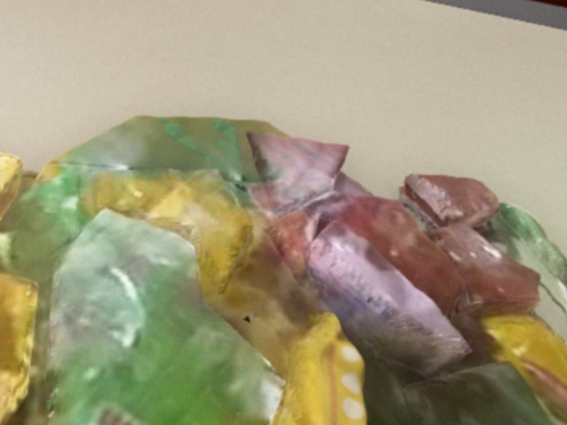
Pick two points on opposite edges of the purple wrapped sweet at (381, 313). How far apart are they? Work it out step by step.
Real size ≈ 3.1 cm
Endpoints: (309, 247), (443, 370)
Size in the image = √((443 - 309)² + (370 - 247)²) = 182 px
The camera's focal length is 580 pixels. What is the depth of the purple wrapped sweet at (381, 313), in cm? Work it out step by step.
Distance = focal length × real size / size in the image = 580 × 3.1 / 182 = 9.9 cm
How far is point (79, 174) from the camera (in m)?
0.121
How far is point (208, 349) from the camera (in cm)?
8.0
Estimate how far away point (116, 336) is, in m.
0.080
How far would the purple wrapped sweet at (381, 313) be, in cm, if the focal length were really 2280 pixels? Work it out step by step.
Distance = focal length × real size / size in the image = 2280 × 3.1 / 182 = 38.8 cm
